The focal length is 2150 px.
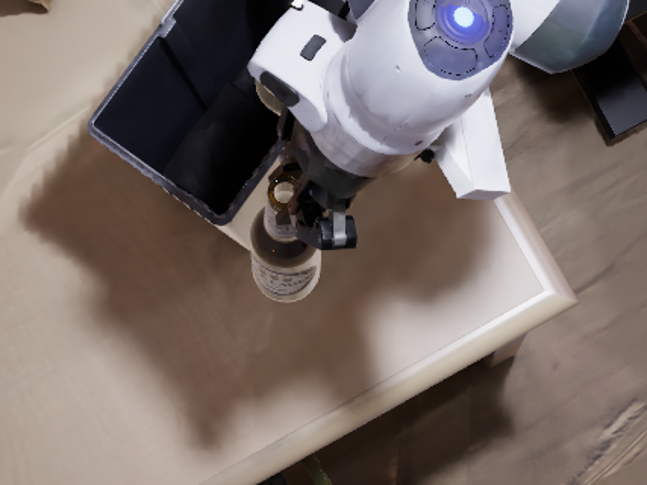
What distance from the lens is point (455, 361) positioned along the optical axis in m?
2.128

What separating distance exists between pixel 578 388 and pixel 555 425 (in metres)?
0.058

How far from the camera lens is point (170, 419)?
6.994ft

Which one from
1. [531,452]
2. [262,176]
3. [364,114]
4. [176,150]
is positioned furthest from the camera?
[531,452]

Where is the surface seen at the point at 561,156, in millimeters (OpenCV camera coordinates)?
(325, -117, 2930)

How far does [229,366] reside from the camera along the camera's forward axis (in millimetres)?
2136

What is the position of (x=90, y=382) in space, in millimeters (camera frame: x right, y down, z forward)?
(-232, 139, 2141)

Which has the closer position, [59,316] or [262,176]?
[262,176]

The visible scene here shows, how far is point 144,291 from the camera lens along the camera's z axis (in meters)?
2.150

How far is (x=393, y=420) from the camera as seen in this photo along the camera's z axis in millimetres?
2897

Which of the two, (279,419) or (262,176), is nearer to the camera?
(262,176)

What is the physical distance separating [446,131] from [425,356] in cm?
67.1

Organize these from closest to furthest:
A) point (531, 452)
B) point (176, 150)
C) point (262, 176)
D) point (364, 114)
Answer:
point (364, 114)
point (262, 176)
point (176, 150)
point (531, 452)

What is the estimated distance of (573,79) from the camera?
294.3 cm

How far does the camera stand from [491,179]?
1488 millimetres

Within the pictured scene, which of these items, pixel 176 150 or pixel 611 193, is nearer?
pixel 176 150

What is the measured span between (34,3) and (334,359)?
0.477 meters

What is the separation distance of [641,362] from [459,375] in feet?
0.804

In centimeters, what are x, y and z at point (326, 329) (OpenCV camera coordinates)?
(0.3, 8.7, 213.6)

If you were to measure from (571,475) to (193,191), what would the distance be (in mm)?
999

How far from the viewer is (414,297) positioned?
2.136m

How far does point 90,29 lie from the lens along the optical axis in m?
2.189
